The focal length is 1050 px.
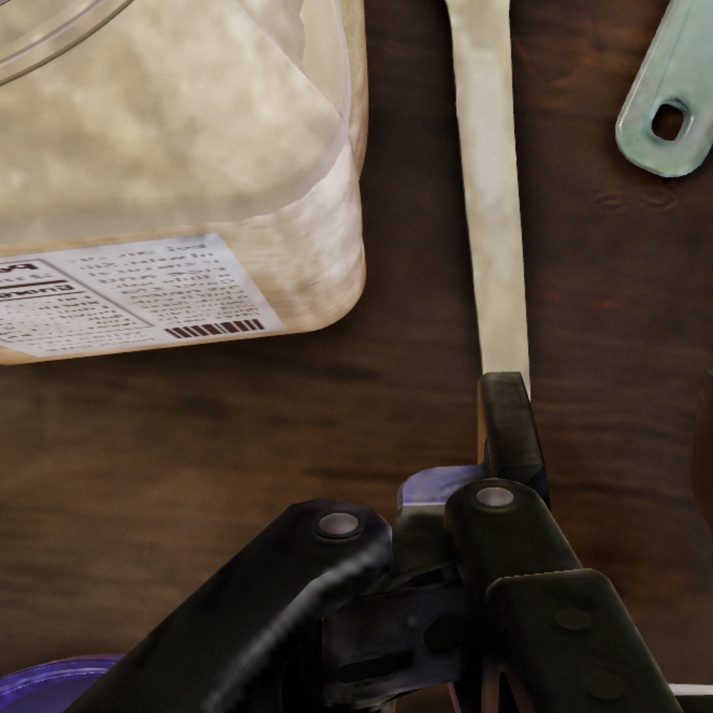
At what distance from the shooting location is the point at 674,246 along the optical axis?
0.762 feet

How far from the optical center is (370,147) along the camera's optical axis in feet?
0.776

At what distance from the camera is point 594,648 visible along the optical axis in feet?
0.294

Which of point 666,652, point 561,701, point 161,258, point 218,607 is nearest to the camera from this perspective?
point 561,701

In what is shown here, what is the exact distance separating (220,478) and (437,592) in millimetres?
119

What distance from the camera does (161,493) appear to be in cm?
23.0

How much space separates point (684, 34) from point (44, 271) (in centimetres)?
15.2

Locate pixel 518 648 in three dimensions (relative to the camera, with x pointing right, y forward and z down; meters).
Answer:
(0.014, 0.092, 0.026)

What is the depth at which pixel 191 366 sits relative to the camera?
9.15 inches

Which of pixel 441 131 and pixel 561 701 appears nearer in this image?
pixel 561 701

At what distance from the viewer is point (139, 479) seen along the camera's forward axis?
230 millimetres

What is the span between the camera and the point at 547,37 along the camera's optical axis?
0.781 feet

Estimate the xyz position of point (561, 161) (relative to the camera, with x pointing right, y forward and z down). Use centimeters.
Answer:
(4.6, 23.5, -4.4)

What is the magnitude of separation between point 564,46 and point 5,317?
140 millimetres

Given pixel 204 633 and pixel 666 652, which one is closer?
pixel 204 633

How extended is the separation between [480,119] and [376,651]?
141 millimetres

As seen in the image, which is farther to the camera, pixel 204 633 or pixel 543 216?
pixel 543 216

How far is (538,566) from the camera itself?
0.356 feet

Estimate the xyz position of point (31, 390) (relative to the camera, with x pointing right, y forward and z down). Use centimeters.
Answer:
(-7.1, 23.3, 0.7)

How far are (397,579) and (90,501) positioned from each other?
12.8cm

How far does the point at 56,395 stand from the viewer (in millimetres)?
233

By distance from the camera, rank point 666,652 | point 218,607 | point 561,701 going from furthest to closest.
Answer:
point 666,652 → point 218,607 → point 561,701
